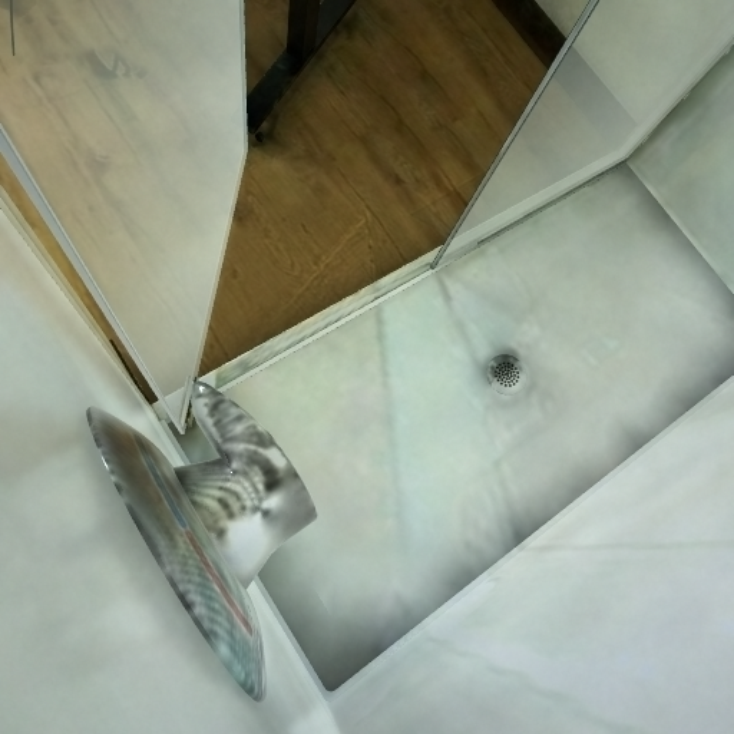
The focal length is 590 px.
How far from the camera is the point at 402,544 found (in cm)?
133.7

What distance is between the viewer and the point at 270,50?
170.5 cm

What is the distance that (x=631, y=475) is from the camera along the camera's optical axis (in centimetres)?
138.1

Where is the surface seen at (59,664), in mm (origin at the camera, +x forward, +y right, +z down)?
(94, -49, 47)

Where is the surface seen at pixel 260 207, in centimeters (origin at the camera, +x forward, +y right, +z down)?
(154.7, -28.0, -41.9)

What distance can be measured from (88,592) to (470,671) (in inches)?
36.13

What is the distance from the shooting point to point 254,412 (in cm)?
136.9

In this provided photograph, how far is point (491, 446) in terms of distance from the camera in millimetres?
1444

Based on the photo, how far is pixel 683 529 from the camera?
0.909 m

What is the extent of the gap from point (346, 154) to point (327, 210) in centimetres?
19.0

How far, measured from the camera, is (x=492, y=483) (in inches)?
55.77

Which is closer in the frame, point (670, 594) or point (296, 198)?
point (670, 594)

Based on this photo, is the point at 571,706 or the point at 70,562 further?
the point at 571,706

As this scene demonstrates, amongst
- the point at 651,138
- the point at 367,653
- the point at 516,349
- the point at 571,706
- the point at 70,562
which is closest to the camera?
the point at 70,562

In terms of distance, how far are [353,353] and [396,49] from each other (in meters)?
0.993

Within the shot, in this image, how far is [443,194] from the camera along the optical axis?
1.660 metres

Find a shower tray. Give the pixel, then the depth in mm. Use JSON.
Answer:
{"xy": [598, 331], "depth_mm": 1596}

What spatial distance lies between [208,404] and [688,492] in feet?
3.239
